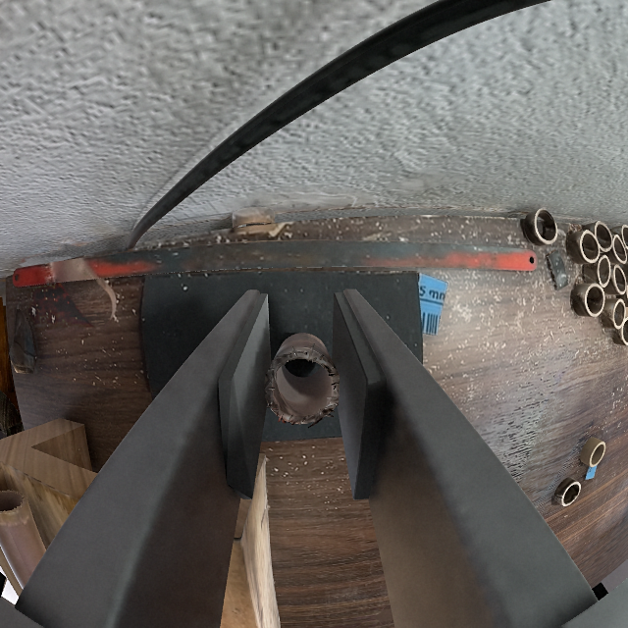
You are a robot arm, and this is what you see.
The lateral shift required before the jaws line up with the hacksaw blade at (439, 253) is 65 mm to the right.
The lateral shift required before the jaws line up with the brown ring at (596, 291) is 180 mm to the right.
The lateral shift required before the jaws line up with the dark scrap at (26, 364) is 171 mm to the left.
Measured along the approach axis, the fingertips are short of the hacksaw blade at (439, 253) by 47 mm.
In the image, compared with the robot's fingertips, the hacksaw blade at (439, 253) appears higher.
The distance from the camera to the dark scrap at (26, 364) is 127 mm.
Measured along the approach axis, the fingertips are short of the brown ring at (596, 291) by 36 mm.
